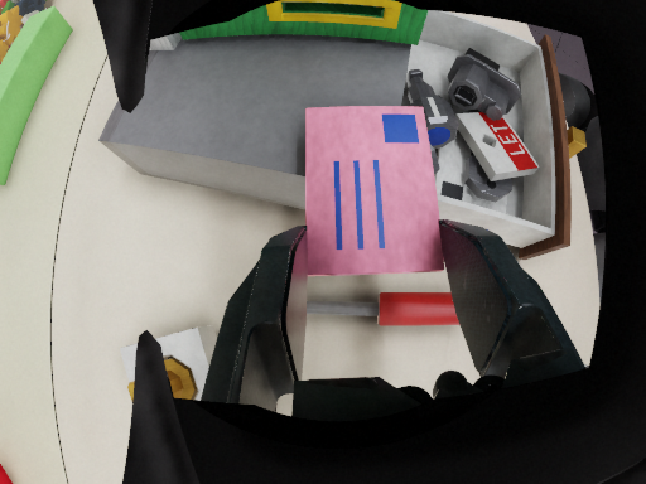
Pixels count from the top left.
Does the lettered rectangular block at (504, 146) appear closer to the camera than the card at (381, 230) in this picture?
No.
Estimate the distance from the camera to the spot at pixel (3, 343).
0.171 m.
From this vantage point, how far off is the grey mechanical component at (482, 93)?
0.164 m.
